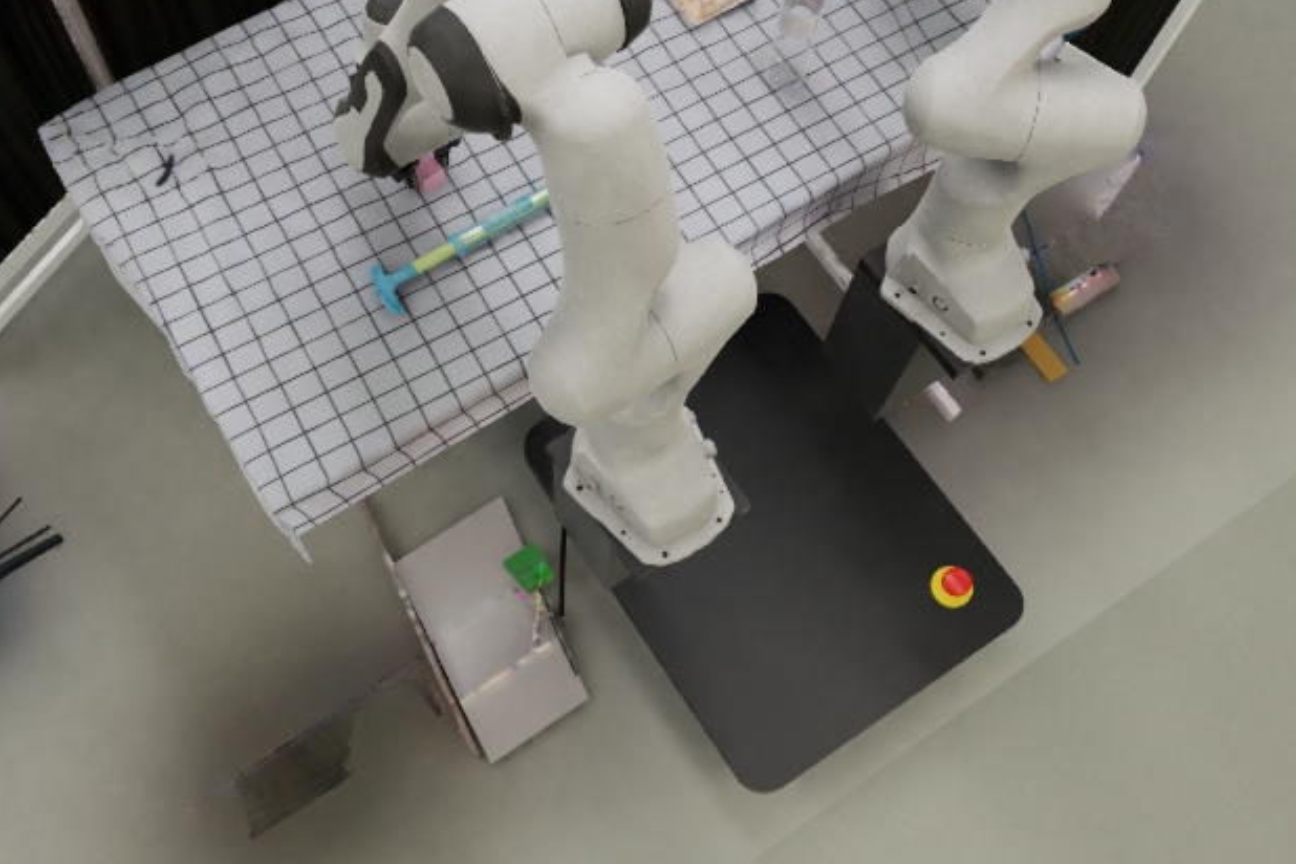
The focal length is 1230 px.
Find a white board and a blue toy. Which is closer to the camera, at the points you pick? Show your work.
White board: at (502, 619), depth ≈ 211.4 cm
Blue toy: at (519, 212), depth ≈ 166.2 cm
Comparison: 166.2 < 211.4
Closer to the camera: blue toy
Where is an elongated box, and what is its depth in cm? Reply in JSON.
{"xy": [1076, 290], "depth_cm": 236.7}
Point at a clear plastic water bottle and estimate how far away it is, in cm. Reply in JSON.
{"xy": [795, 57], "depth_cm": 171.0}
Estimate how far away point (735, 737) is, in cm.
191.7
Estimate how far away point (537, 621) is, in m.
2.113
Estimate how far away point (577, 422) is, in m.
1.199
